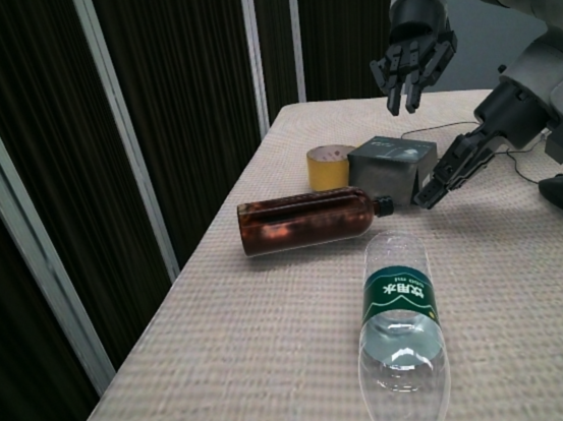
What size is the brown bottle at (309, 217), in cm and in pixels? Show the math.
True span ≈ 17.4 cm
Endpoints: (240, 231), (378, 205)
Span in the image = √((378 - 240)² + (231 - 205)²) = 140 px
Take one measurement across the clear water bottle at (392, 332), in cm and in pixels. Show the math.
True span ≈ 5.8 cm
Endpoints: (360, 332), (441, 332)
Span in the image = 441 - 360 = 81 px
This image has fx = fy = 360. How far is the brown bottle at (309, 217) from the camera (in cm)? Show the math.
Distance = focal length · true span / span in the image = 360 · 17.4 / 140 = 44.7 cm
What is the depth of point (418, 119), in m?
0.964
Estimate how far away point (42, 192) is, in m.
0.549
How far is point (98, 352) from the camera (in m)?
0.633
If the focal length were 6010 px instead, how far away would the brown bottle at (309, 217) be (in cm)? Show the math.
Distance = focal length · true span / span in the image = 6010 · 17.4 / 140 = 747.0 cm
